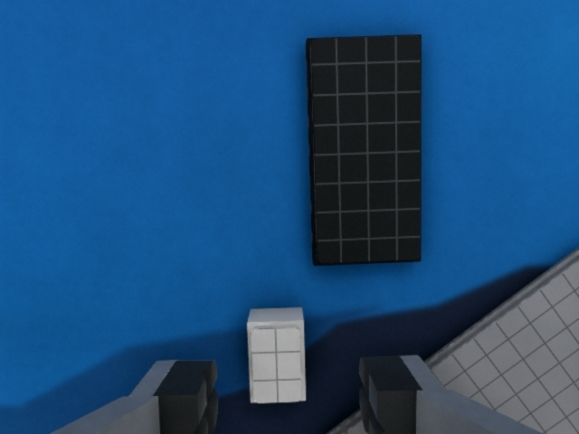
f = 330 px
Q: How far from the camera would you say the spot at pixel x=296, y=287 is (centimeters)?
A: 9.9 cm.
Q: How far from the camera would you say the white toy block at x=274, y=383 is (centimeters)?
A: 9.0 cm.
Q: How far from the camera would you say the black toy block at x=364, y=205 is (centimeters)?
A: 9.2 cm.
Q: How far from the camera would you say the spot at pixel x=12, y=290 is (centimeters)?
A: 9.8 cm.
